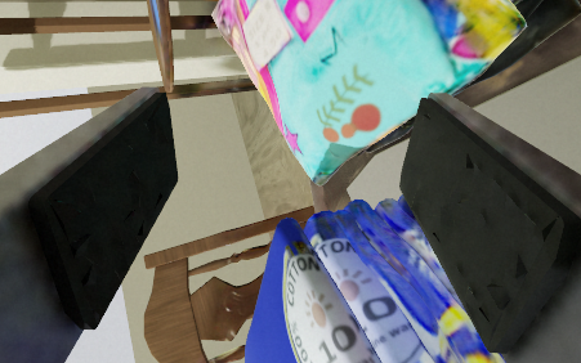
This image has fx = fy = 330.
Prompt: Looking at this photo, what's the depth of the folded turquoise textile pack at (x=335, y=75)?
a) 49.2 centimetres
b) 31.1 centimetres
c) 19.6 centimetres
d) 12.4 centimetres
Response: c

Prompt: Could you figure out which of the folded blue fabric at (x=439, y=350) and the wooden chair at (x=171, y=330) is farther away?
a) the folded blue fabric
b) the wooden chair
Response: b

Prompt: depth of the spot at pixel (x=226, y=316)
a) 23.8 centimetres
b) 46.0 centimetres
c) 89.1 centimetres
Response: c

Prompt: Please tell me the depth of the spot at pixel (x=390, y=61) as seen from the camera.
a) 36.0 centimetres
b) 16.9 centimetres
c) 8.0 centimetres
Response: b

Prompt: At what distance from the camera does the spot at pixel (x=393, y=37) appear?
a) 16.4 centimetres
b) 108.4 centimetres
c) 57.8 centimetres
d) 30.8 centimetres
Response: a

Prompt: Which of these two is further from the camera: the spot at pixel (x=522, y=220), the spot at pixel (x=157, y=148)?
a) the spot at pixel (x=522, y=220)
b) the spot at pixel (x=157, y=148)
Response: b

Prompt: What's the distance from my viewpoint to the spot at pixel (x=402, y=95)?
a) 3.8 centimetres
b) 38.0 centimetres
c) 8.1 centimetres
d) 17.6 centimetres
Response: d

